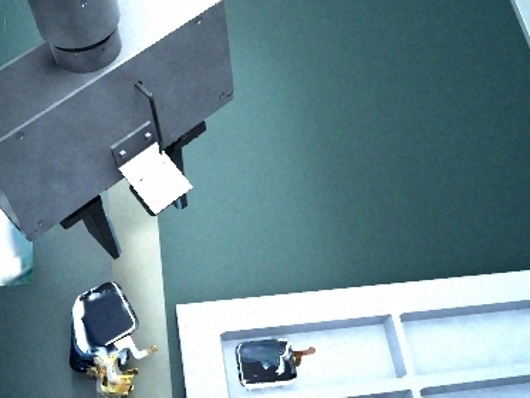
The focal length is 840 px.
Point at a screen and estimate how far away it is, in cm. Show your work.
Location: (263, 354)
Endpoints: (237, 366), (300, 359)
Span in the image = sqrt((300 - 237)^2 + (366 - 359)^2) = 63 px
Real span ≈ 5.2 cm
Distance from the camera = focal length * real span / span in the image = 840 * 5.2 / 63 = 69.3 cm
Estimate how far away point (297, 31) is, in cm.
88.2
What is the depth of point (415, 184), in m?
0.79
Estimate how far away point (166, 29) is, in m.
0.45
